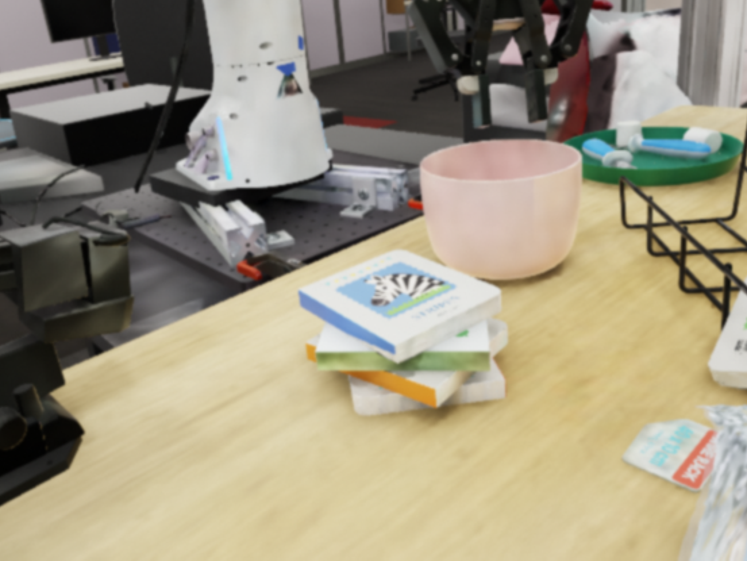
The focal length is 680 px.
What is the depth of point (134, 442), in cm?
40.5
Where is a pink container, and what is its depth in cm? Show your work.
Position in the image: (495, 227)
Edge pixels: (424, 209), (579, 209)
Size in the image = 579 - 424 = 155 px
True size: about 11.7 cm
Distance from the camera = focal length * true size / size in the image = 680 * 11.7 / 155 = 51.3 cm
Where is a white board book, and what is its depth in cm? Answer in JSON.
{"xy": [338, 345], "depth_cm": 40.3}
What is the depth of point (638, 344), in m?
0.435
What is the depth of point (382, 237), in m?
0.667
